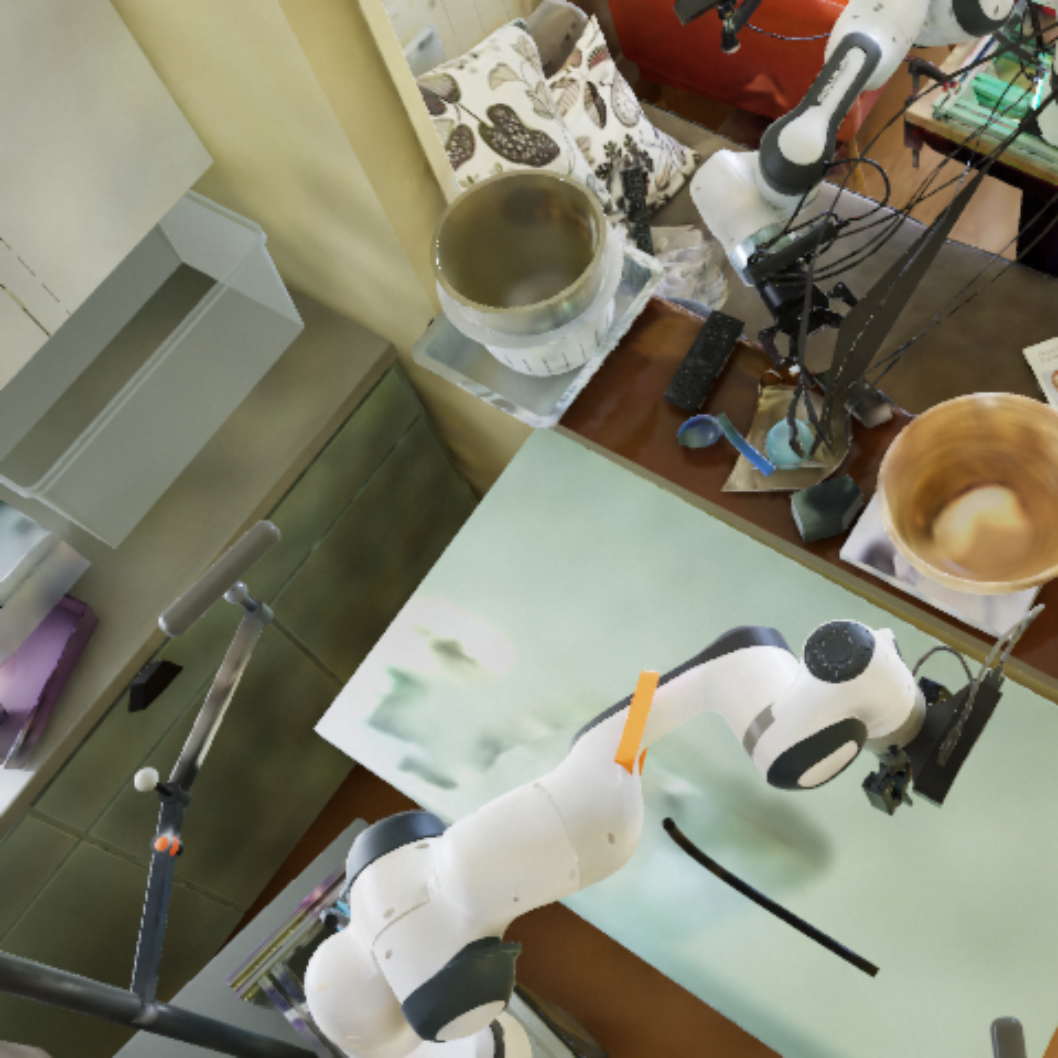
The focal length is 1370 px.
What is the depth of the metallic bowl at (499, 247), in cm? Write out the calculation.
Real span ≈ 24.0 cm
Opposite edges: (430, 253), (603, 253)
Span in the image = 603 − 430 = 173 px
Depth = focal length × real span ÷ span in the image = 1370 × 24.0 ÷ 173 = 190.1 cm
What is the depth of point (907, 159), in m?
3.485
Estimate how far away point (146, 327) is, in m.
2.370
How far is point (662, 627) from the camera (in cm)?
200.3
